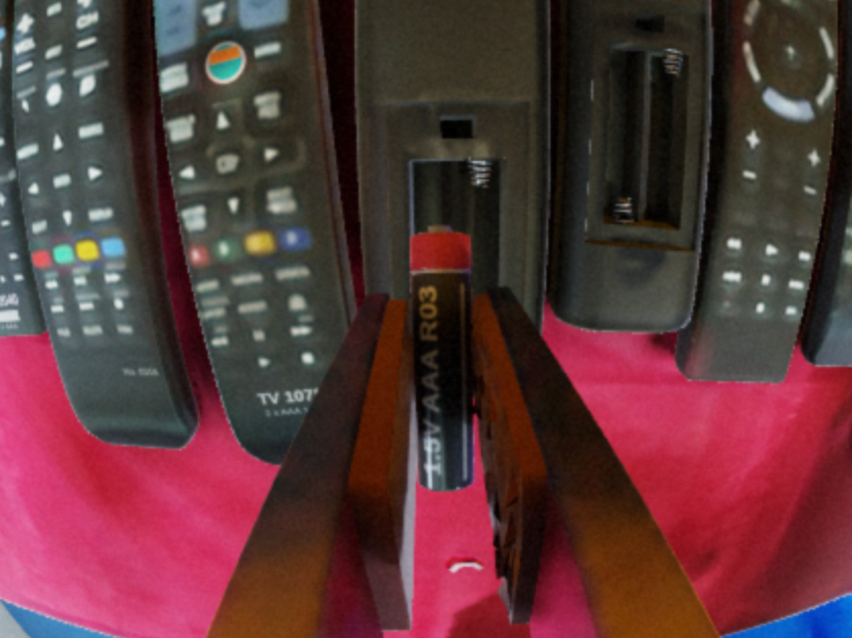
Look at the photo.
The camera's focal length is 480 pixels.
1. How much should the claw move across and up or down to aim at the long black remote located at (x=68, y=100)?
Move 103 mm left and 57 mm up to align with the long black remote located at (x=68, y=100).
2. What is the remaining forward travel for the fingers to reach the long black remote located at (x=68, y=100)?
It's 48 mm.
